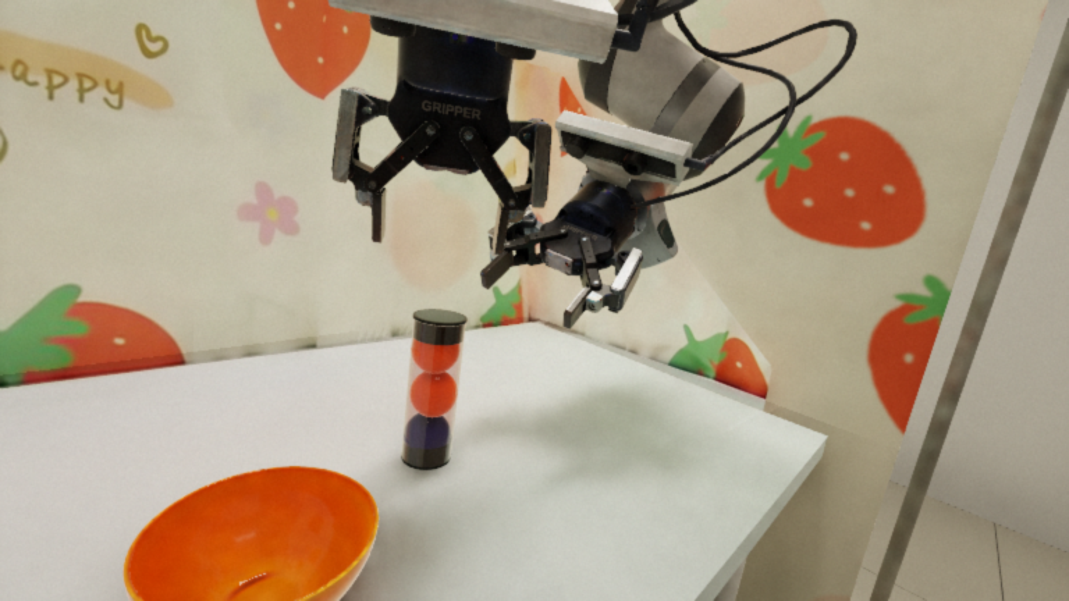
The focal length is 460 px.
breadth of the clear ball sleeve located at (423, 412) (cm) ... 4.4
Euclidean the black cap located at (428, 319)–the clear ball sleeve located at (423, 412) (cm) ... 8.1
